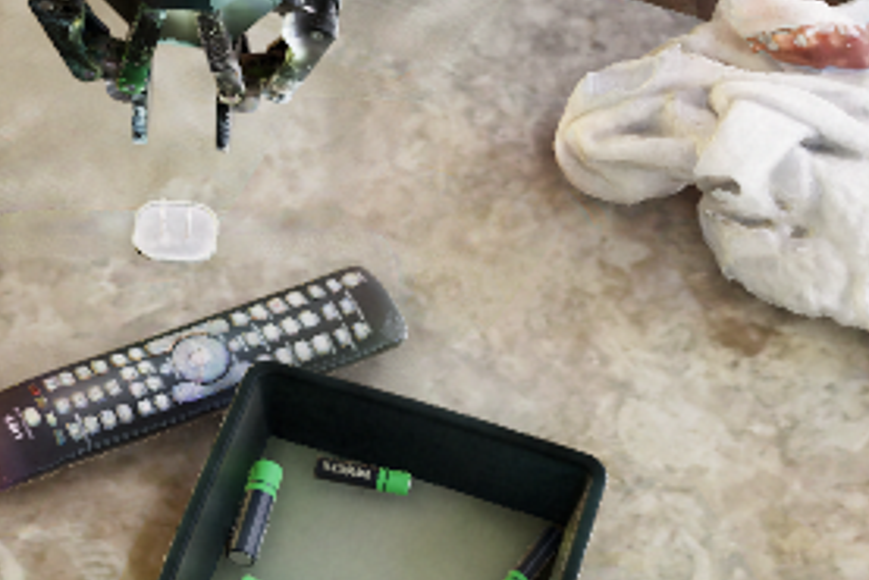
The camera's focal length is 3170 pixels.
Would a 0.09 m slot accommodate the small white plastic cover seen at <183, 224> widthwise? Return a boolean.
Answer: True
